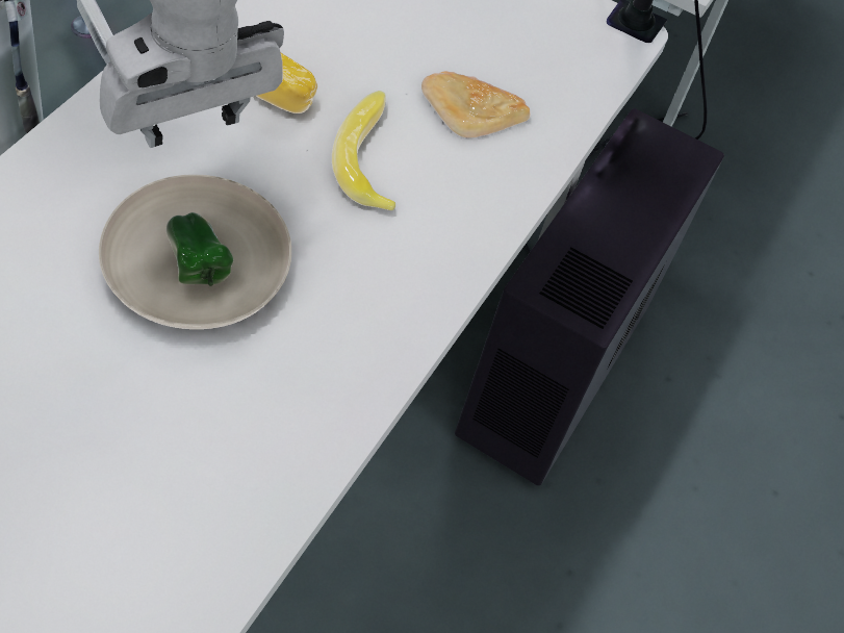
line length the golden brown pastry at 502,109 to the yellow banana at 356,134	0.2 m
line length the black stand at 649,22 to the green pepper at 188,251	0.8 m
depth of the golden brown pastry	1.7 m
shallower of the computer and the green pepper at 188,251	The green pepper
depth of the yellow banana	1.6 m
